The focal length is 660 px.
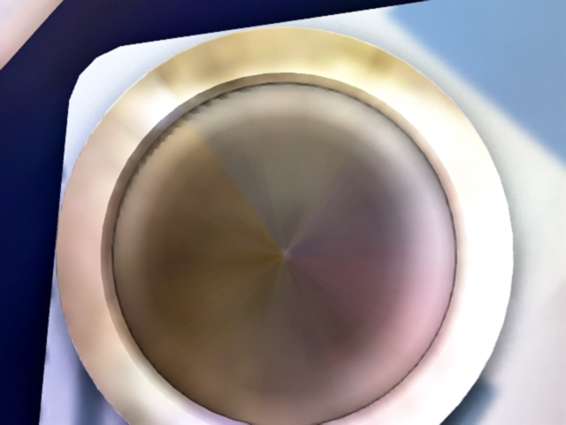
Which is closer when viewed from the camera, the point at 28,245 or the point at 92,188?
the point at 92,188

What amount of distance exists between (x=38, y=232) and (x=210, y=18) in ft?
0.130

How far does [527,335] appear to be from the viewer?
8.3cm

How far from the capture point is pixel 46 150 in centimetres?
9.6

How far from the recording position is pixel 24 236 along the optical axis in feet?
0.314

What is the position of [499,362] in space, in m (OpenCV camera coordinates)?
(0.027, 0.019, 0.083)

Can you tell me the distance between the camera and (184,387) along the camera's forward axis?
0.078 meters

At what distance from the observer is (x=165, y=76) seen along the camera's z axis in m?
0.075

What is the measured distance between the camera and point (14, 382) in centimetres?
9.6

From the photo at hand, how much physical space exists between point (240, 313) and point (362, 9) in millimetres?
48

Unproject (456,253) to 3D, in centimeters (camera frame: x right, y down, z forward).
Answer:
(2.1, 0.5, 7.8)

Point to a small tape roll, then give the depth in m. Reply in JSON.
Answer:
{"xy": [310, 192], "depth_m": 0.078}

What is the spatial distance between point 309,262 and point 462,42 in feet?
0.112

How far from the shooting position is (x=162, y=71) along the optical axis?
7.5 cm

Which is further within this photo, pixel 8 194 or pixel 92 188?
pixel 8 194

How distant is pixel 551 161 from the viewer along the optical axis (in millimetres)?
83
